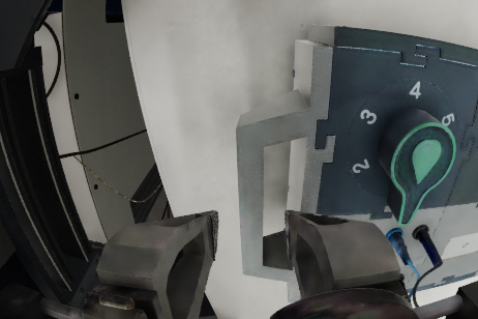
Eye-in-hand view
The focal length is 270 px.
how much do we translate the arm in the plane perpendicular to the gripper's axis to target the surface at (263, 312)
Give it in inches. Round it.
0 right / 10 down

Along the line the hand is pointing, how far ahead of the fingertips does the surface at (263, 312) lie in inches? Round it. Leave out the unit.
7

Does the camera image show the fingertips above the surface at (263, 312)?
yes

